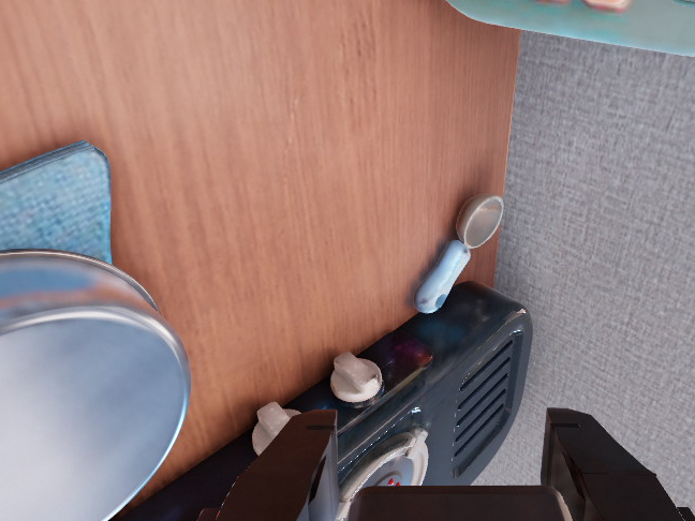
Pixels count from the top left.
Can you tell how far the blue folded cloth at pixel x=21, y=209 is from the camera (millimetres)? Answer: ~167 millimetres.
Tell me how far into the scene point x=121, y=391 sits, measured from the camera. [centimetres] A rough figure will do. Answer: ~18 centimetres.
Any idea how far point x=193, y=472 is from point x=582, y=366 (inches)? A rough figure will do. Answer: ~11 inches.
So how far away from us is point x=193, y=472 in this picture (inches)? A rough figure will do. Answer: ~10 inches.
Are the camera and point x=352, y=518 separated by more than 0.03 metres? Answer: Yep.
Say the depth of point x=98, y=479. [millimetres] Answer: ~183 millimetres.
